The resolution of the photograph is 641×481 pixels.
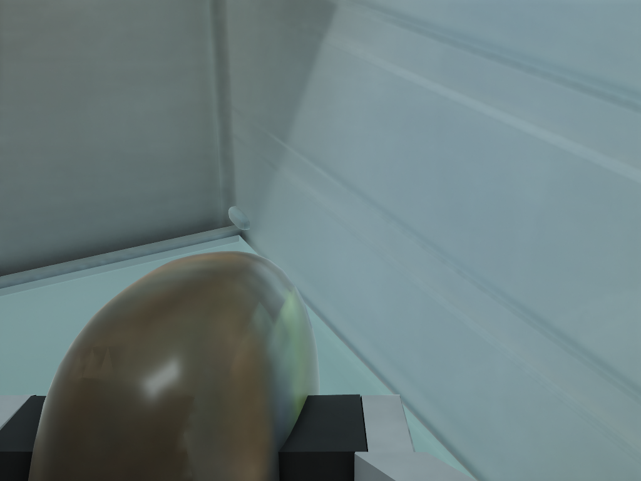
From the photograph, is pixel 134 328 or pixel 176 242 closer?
pixel 134 328

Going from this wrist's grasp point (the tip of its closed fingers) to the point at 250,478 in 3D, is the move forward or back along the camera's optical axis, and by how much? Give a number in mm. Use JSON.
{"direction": "back", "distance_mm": 25}

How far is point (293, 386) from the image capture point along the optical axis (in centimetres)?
8.5

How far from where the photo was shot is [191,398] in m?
0.070

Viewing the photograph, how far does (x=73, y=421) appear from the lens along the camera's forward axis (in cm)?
7.1

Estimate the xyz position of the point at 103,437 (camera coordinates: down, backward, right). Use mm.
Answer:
(18, -70, -20)

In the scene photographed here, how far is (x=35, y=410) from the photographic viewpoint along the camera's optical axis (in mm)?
88

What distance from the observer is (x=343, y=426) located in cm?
8.4

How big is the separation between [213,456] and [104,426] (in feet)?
0.035

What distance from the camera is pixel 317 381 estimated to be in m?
0.100

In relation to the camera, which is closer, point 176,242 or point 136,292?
point 136,292

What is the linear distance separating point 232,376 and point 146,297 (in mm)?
14

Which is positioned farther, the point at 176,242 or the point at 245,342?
the point at 176,242

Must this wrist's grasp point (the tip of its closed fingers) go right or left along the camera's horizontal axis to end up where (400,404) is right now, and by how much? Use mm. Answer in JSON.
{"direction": "right", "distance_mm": 25}

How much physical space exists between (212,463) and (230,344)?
1.2 centimetres

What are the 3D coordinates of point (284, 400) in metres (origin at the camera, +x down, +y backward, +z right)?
(0.017, -0.081, -0.004)

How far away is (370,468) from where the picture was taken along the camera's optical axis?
75mm

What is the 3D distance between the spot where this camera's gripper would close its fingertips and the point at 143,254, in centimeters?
30.0

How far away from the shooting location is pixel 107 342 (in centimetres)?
7.4

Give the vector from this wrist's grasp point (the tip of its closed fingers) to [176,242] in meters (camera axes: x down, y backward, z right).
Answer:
(-0.025, -0.298, -0.061)

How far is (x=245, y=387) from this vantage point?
0.074 metres

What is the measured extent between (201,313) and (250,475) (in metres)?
0.017

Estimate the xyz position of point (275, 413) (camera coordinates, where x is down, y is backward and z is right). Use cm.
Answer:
(1.8, -7.8, -0.5)
